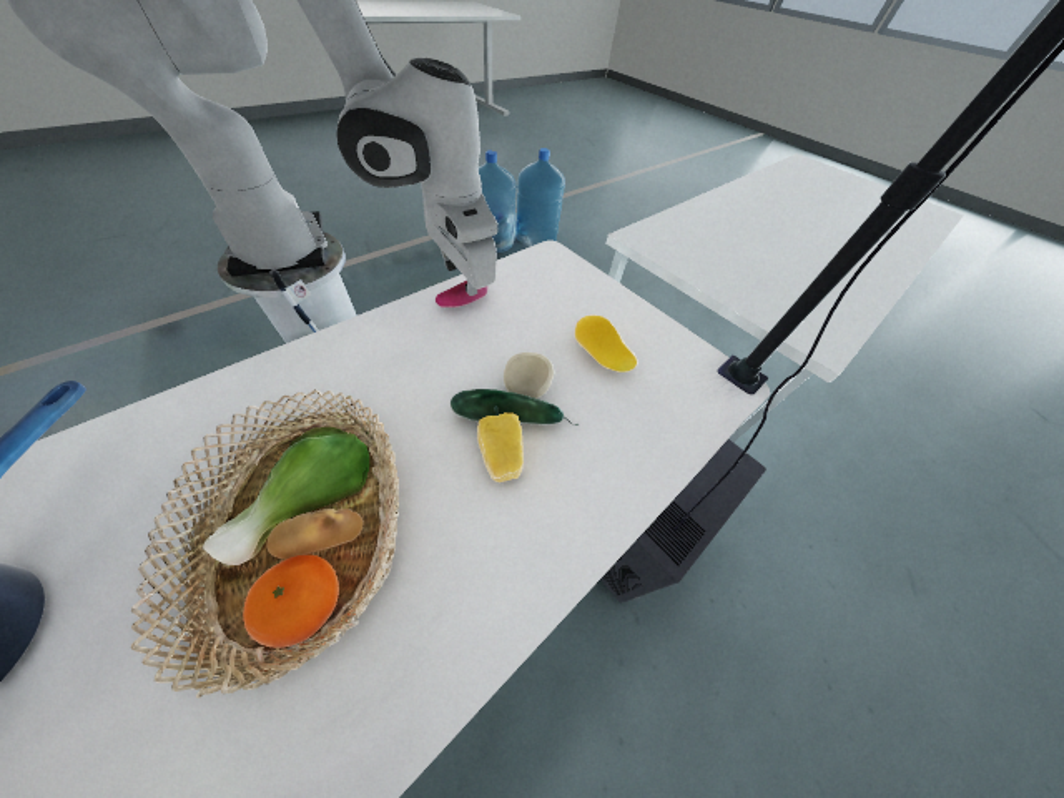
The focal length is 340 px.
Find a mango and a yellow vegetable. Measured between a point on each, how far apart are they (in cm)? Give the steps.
Mango: at (599, 343), depth ≈ 58.2 cm
Yellow vegetable: at (504, 434), depth ≈ 45.8 cm
Difference in the image plane ≈ 20.8 cm
Depth difference = 58.2 − 45.8 = 12.4 cm
Total distance = √(difference in the image plane² + depth difference²) = √(20.8² + 12.4²) = 24.2 cm
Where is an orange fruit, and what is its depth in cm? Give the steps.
Pixel: (300, 612)
Opposite edges: (262, 573), (319, 629)
Size in pixels = √((319 − 262)² + (629 − 573)²) = 80 px
Real size ≈ 7.6 cm
Depth = focal length × real size / size in pixels = 340 × 7.6 / 80 = 32.3 cm
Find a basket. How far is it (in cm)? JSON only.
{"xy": [228, 649], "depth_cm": 33.0}
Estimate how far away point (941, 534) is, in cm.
128.6
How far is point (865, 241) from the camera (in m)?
0.416
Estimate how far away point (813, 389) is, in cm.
167.2
